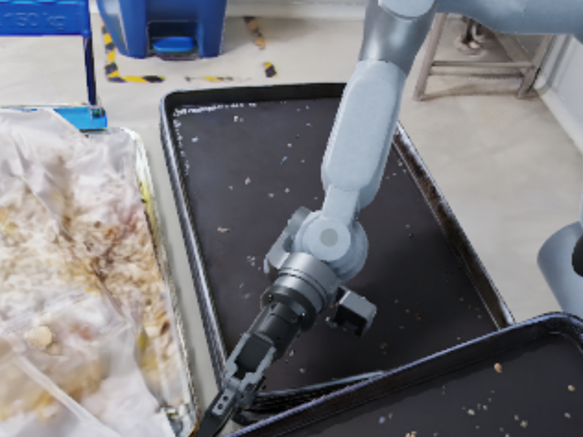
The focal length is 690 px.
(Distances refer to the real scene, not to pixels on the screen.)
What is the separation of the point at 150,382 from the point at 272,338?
8.99 inches

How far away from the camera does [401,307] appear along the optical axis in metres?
0.939

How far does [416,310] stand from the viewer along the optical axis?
3.075 feet

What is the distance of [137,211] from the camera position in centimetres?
108.4

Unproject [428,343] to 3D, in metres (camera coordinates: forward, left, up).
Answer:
(0.901, -0.184, -0.167)

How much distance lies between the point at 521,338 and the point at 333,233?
248mm

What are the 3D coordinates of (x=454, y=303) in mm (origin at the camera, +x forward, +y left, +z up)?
(954, -232, -121)

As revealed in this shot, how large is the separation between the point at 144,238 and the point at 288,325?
0.363 metres

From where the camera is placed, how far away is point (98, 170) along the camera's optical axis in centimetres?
110.6

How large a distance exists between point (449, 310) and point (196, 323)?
351 millimetres

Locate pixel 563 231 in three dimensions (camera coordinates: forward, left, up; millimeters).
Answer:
(1088, -447, -22)

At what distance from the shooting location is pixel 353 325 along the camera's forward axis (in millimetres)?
820

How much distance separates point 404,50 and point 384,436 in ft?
1.580

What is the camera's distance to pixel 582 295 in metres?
1.025

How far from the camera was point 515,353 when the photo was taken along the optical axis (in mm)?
745

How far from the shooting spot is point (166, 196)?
44.52 inches

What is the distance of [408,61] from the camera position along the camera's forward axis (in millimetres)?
892

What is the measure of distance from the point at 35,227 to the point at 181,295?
0.724 ft
